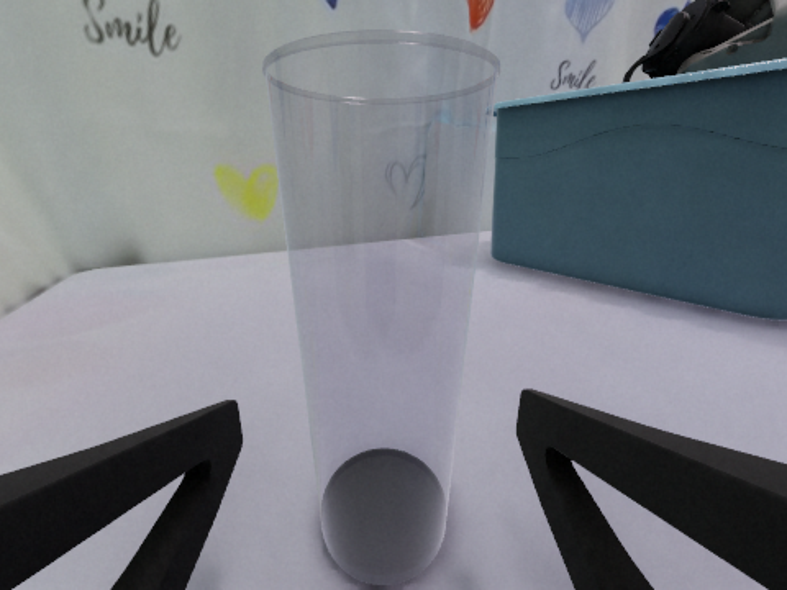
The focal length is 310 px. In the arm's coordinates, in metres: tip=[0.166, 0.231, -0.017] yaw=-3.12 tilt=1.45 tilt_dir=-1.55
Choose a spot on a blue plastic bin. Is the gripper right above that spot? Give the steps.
Blue plastic bin: at (628, 205)
Going straight down, the gripper lands at: (380, 538)
Offset right in the picture ≈ 0.230 m
Offset up in the picture ≈ 0.235 m
Picture right, in the arm's axes = (cos(yaw), sin(yaw)) = (cos(-3.12), sin(-3.12)) = (-1.000, -0.022)
Picture up, in the arm's axes = (-sin(yaw), cos(yaw)) = (0.022, -1.000)
Move = offset right · picture right + offset up · picture up = 0.230 · (-1.000, -0.022) + 0.235 · (0.022, -1.000) = (-0.225, -0.240) m
New position = tip + move = (0.166, 0.231) + (-0.225, -0.240) = (-0.059, -0.009) m
Distance to move = √((-0.225)² + (-0.240)²) = 0.329 m
Lined up (within 0.02 m)? 0.329 ≥ 0.02, so no
